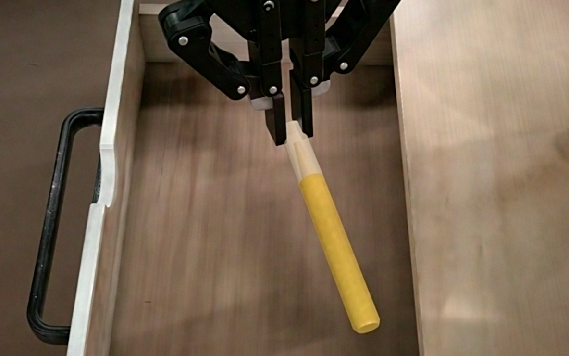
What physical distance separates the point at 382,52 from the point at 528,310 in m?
0.254

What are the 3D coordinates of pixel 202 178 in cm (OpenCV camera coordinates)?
(-5.5, 0.0, 58.8)

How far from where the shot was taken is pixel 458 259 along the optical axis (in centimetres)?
46.2

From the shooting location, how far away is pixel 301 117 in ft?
1.677

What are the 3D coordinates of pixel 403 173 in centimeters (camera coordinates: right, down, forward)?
(6.8, -0.2, 50.7)

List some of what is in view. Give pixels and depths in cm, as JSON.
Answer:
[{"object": "yellow felt pen", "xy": [332, 223], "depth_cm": 48.2}]

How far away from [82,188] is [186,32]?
325 millimetres

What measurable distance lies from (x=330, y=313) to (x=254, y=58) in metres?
0.162

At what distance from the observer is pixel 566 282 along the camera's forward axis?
456 mm

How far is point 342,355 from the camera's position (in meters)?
0.518

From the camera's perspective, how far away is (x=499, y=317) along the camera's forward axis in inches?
17.47

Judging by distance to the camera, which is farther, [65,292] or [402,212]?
[65,292]

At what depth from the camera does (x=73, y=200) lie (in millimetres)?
727

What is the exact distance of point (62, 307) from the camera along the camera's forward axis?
2.202 feet

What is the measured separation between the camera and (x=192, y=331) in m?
0.524

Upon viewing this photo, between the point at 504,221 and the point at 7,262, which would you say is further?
the point at 7,262

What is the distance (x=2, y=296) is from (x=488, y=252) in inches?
15.30

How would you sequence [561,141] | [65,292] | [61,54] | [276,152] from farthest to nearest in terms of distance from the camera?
[61,54]
[65,292]
[276,152]
[561,141]
